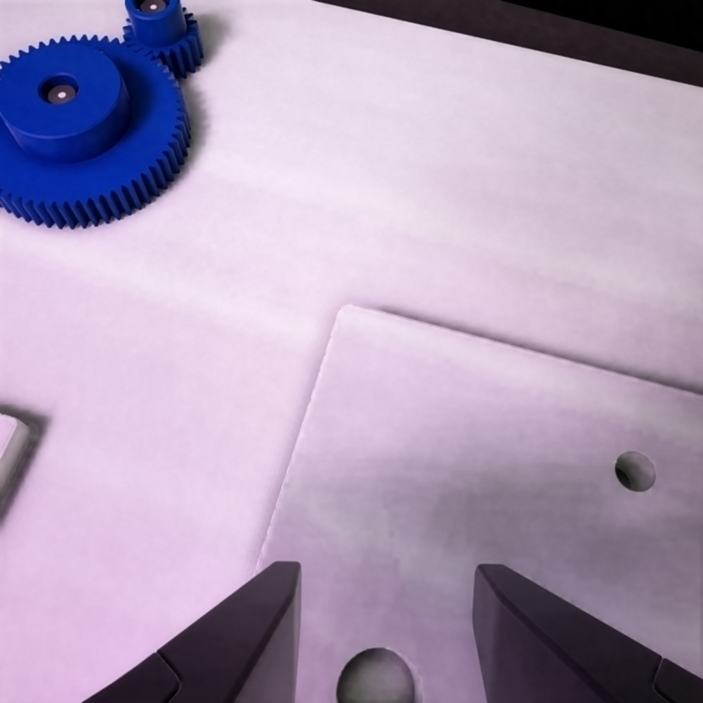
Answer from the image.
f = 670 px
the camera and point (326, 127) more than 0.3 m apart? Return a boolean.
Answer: false
